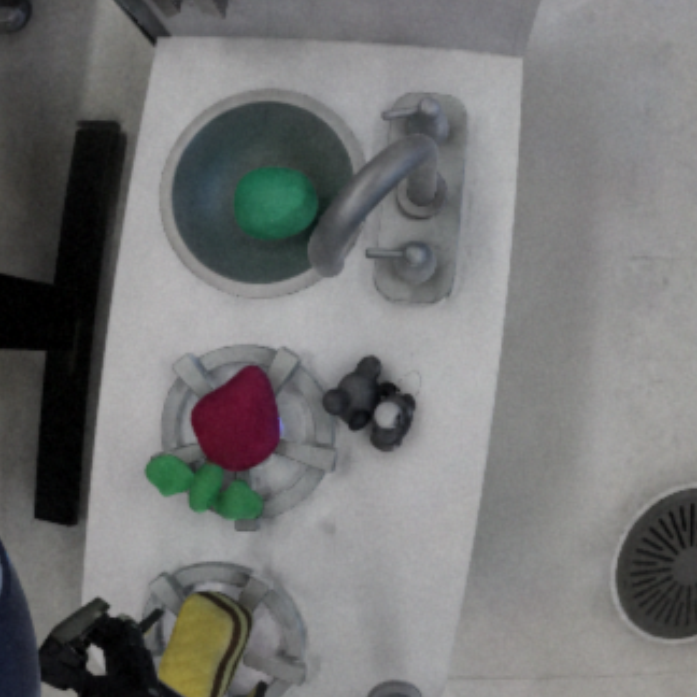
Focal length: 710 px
1. So how far away from us is the point at (482, 22) in this picture?
About 458 mm
2. i need the depth for the small grey plush toy at pixel (364, 403)
About 485 mm
3. Which object has the greater depth, the point at (463, 29) or the grey faucet spout at pixel (375, 186)?
The point at (463, 29)
4. Along the viewing direction, how far away is the point at (226, 515)?
About 490 mm
